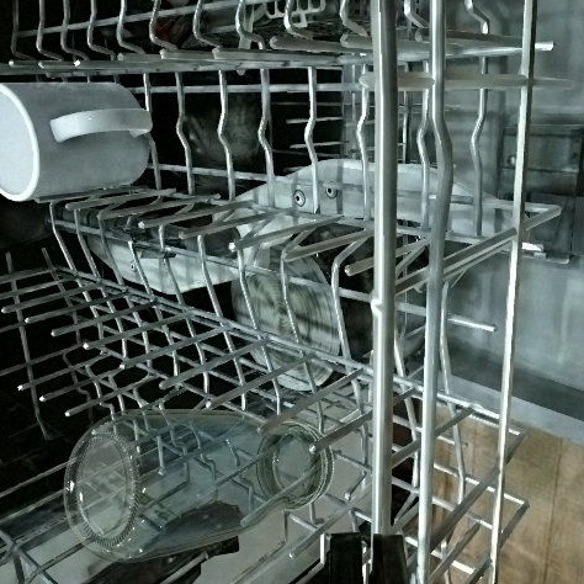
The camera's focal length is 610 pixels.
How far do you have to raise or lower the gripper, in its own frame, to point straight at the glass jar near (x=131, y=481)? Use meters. Move the gripper 0.064m down.
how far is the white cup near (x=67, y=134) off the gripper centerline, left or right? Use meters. That's 0.191m to the left.
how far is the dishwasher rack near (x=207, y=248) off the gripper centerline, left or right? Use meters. That's 0.107m to the left.
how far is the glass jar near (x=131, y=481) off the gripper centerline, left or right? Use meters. That's 0.107m to the left.
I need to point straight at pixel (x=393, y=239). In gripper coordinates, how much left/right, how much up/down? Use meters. Go 0.009m to the right and 0.072m up.
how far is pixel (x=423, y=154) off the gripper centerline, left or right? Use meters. That's 0.037m to the right.
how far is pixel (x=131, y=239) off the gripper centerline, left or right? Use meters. That's 0.172m to the left.
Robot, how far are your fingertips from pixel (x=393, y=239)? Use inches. approx 3.3in
